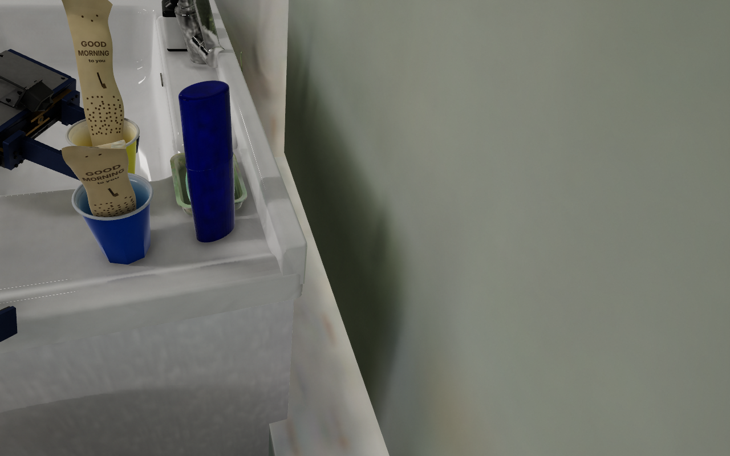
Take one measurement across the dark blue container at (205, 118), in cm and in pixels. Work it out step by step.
Physical size ≈ 5.1 cm
Edge pixels: (185, 164), (233, 159)
Size in the image = sqrt((233 - 185)^2 + (164 - 159)^2) = 48 px
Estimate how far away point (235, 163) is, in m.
0.686
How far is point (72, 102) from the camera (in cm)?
61.9
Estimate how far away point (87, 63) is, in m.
0.563
